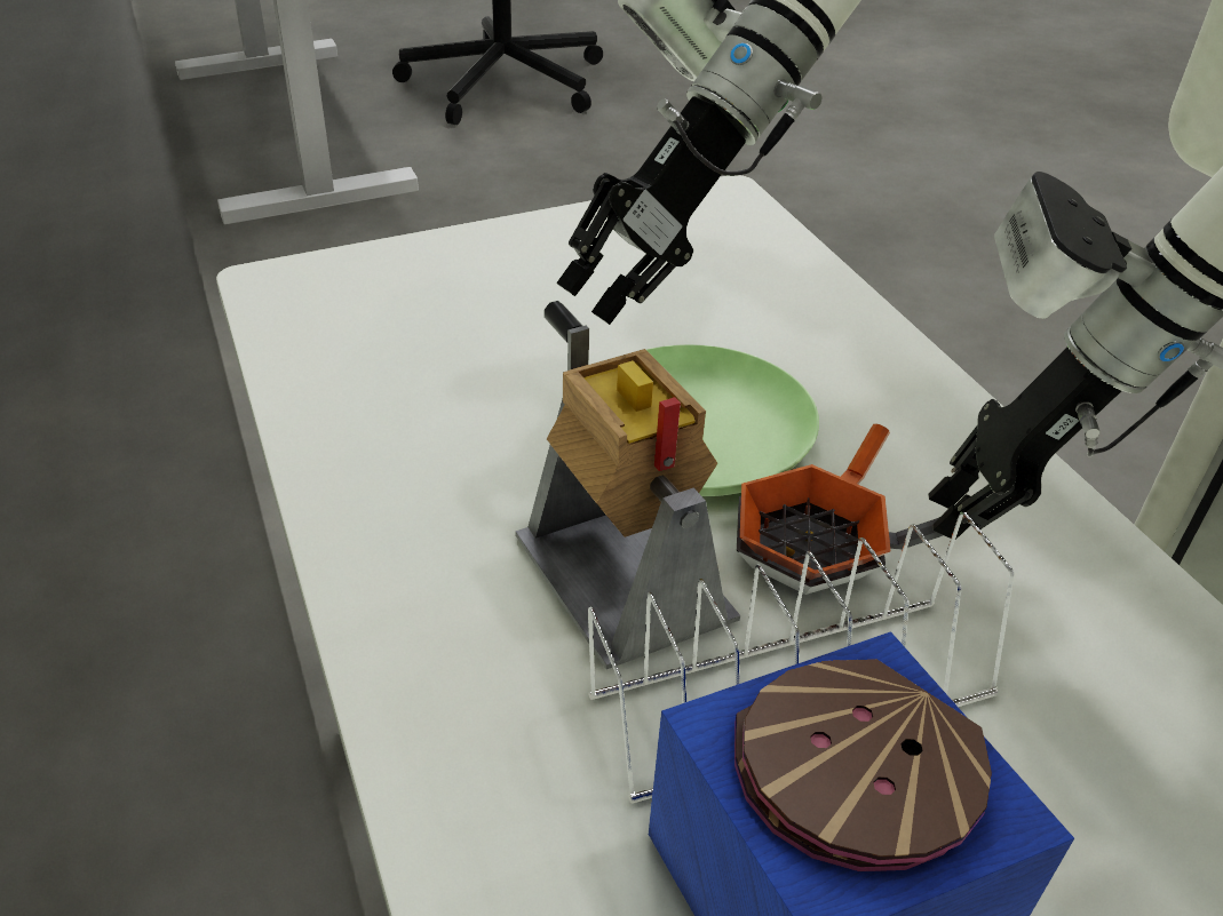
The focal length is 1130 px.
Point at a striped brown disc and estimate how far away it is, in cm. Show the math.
Position in the image: (944, 788)
Opposite edges: (757, 694), (968, 832)
Size in pixels = √((968 − 757)² + (832 − 694)²) = 252 px
Physical size ≈ 11.4 cm
Depth = focal length × physical size / size in pixels = 1130 × 11.4 / 252 = 51.1 cm
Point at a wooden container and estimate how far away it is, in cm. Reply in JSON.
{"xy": [585, 518], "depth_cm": 84.9}
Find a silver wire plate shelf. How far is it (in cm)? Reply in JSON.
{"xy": [992, 691], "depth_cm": 72.3}
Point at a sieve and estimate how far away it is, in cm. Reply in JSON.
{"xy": [801, 479], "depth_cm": 84.1}
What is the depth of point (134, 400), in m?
2.268
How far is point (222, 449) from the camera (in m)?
2.143
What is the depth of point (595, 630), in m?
0.771
